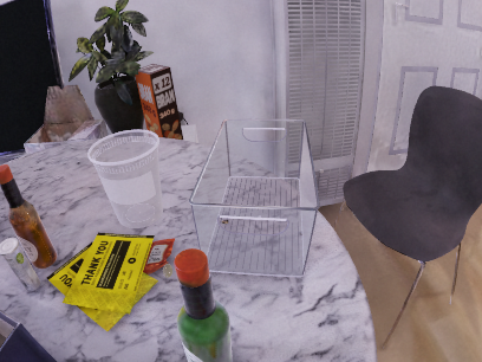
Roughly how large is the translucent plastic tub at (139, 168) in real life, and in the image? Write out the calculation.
True size ≈ 16.4 cm
Edge pixels: (122, 131), (127, 226)
Apparent size = √((127 - 122)² + (226 - 131)²) = 95 px
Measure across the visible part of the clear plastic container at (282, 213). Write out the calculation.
True size ≈ 15.7 cm
Edge pixels: (190, 198), (318, 198)
Apparent size = 318 - 190 = 128 px
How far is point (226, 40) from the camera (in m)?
1.228
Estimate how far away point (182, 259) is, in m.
0.214
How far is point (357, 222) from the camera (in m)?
1.494
